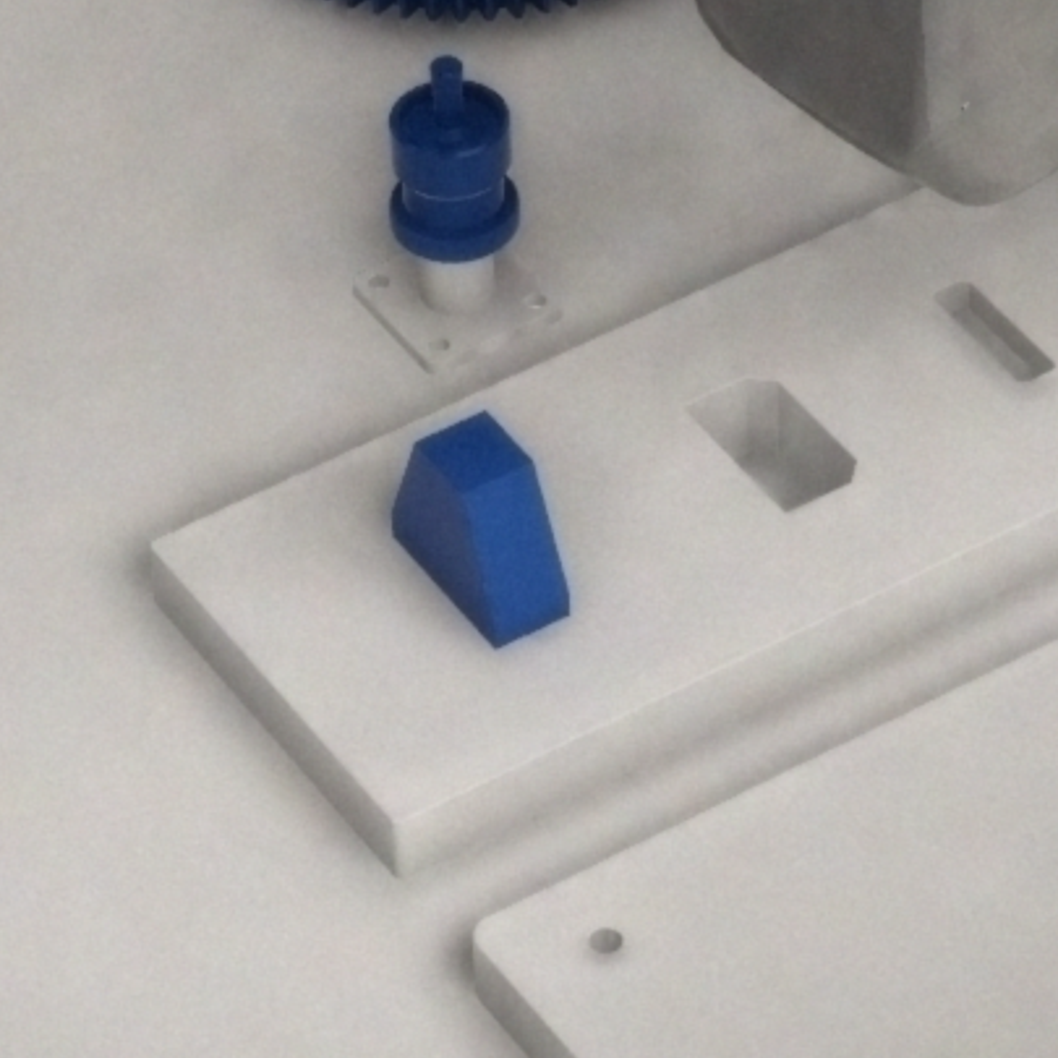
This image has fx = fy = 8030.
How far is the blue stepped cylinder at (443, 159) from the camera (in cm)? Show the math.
True size ≈ 1.3 cm
Edges: (392, 159), (512, 159)
Apparent size = 512 − 392 = 120 px
Distance from the camera = focal length × true size / apparent size = 8030 × 1.3 / 120 = 87.0 cm
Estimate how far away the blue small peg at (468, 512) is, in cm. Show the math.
True size ≈ 2.3 cm
Edges: (432, 433), (525, 634)
Apparent size = √((525 − 432)² + (634 − 433)²) = 221 px
Distance from the camera = focal length × true size / apparent size = 8030 × 2.3 / 221 = 83.6 cm
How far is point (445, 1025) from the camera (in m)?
0.796
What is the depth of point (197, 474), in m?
0.859
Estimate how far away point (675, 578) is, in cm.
83.1
